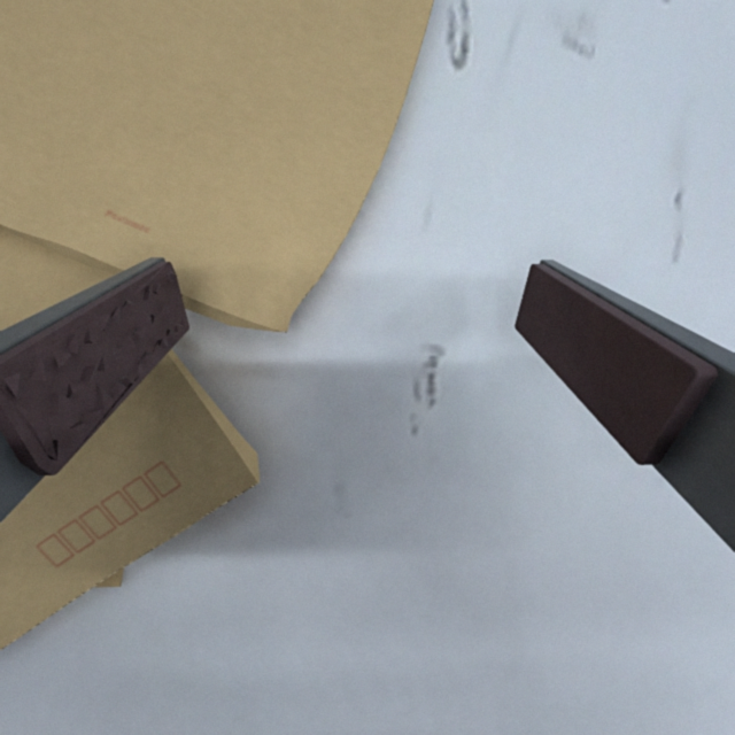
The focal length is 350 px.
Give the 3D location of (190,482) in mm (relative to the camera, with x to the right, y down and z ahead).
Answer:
(-60, 39, 117)

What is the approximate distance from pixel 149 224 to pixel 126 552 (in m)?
0.113

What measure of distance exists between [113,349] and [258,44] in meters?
0.113

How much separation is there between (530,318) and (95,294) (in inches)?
3.95

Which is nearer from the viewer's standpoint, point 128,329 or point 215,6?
point 128,329

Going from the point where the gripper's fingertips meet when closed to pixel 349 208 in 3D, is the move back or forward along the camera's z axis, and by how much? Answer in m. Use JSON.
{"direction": "forward", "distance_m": 0.021}

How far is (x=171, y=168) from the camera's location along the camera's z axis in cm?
11.3

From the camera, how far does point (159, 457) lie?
0.116m

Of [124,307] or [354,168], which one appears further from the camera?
[354,168]

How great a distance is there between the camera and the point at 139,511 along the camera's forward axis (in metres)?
0.120

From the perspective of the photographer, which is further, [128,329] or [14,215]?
[14,215]

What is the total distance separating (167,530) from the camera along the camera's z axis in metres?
0.120

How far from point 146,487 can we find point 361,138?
5.49 inches

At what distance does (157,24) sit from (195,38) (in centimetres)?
1.2

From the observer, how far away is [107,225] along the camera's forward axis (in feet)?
0.359

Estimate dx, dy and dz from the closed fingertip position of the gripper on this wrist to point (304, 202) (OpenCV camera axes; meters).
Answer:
(-0.018, -0.036, 0.019)

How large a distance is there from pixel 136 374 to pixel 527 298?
99 millimetres

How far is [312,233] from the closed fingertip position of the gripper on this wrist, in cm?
3.6

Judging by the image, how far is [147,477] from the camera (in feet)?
0.387

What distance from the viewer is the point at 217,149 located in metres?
0.114

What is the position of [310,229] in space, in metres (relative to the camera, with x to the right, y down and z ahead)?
(-0.019, -0.047, 0.117)

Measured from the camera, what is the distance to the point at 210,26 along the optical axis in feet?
0.369

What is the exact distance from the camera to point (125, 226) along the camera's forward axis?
0.110 meters

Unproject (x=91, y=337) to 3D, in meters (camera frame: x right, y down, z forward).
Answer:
(-0.049, -0.005, 0.061)

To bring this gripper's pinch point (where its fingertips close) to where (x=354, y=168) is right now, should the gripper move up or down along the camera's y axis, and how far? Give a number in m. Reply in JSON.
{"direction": "up", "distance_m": 0.048}
